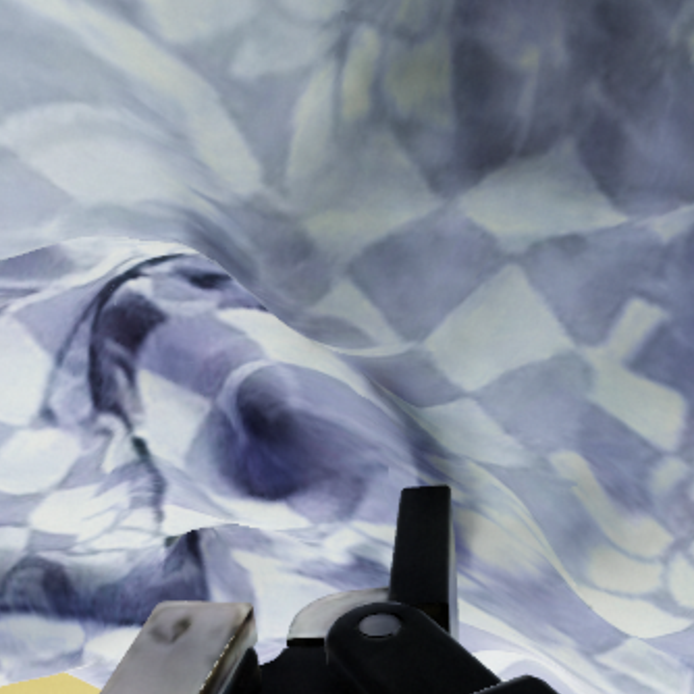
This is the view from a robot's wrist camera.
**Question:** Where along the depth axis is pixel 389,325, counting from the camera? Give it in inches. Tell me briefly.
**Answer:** Looking through the camera, pixel 389,325 is about 4.9 in away.

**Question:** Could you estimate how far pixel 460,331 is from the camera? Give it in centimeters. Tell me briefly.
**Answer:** From the lens, pixel 460,331 is about 13.0 cm away.

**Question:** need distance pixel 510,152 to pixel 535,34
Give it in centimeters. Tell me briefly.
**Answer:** Between pixel 510,152 and pixel 535,34, the distance is 1.1 cm.

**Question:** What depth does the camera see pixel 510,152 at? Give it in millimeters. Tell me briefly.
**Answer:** From where the picture was taken, pixel 510,152 is about 113 mm away.

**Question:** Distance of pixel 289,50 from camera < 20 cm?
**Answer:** Yep.

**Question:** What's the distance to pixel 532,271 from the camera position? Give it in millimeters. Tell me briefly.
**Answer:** The depth of pixel 532,271 is 126 mm.

